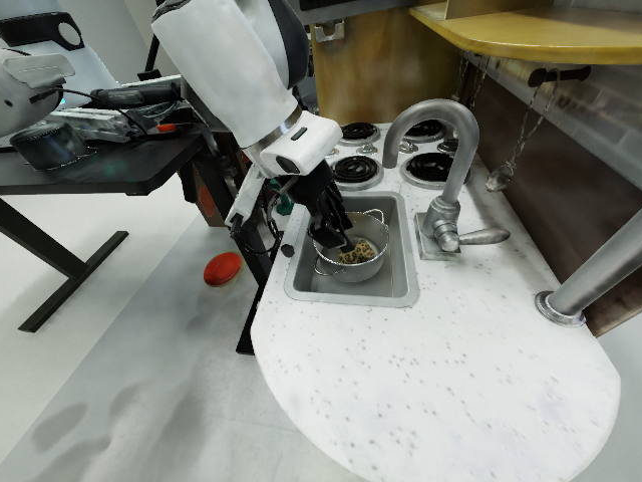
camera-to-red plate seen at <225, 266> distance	111.6 centimeters
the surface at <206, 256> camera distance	121.6 centimeters
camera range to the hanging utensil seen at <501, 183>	34.9 centimeters
